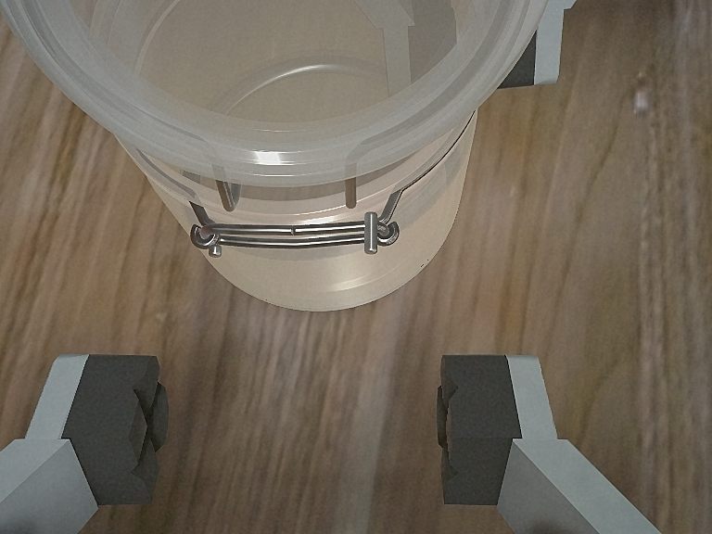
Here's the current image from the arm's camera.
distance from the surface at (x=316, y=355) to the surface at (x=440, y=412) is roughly 13 cm
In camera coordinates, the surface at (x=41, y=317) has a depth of 26 cm.
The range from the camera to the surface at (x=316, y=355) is 26 cm.
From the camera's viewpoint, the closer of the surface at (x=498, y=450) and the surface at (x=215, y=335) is the surface at (x=498, y=450).
